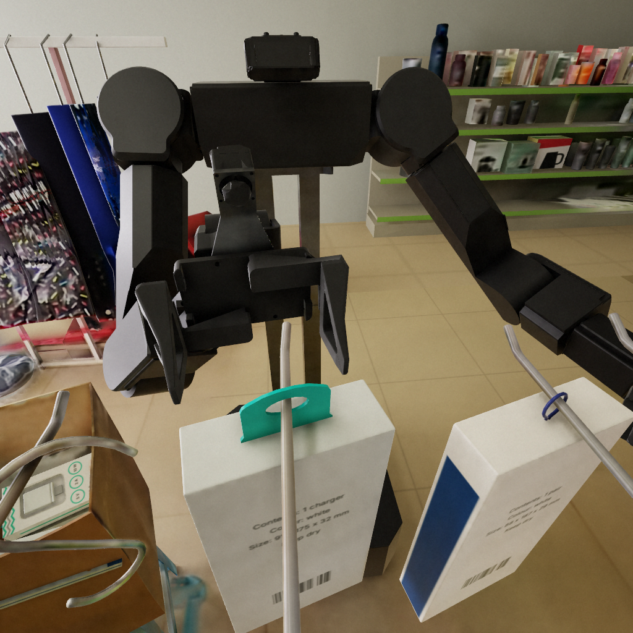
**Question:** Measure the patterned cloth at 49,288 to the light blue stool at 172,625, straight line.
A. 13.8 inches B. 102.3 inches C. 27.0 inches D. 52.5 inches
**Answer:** D.

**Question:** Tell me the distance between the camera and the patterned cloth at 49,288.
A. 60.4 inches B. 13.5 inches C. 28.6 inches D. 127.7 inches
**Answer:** A.

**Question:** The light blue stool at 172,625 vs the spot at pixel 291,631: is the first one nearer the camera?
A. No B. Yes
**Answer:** A.

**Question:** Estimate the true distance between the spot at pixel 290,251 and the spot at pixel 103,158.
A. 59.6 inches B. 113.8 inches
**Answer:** A.

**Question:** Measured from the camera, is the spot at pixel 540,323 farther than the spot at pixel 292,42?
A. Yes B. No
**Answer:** A.

